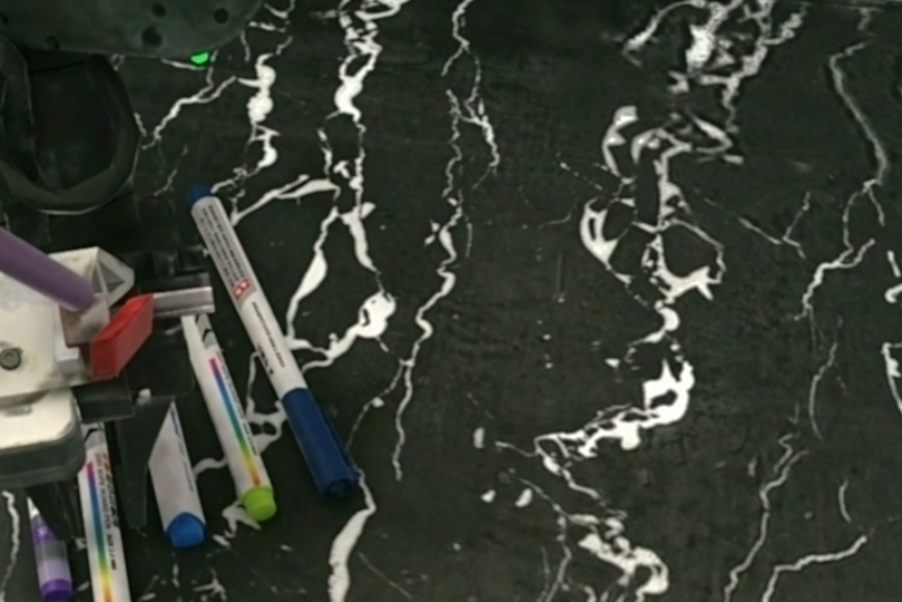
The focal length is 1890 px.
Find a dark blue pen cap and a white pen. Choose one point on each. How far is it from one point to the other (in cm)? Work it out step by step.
Dark blue pen cap: pixel (309, 429), depth ≈ 63.0 cm
White pen: pixel (98, 483), depth ≈ 61.9 cm
Offset in the image plane ≈ 7.0 cm
Depth offset = 63.0 − 61.9 = 1.1 cm
Straight-line distance = √(offset in the image plane² + depth offset²) = √(7.0² + 1.1²) = 7.1 cm
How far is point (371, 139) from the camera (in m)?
0.715
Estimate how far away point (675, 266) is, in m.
0.684
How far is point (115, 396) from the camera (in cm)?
42.9
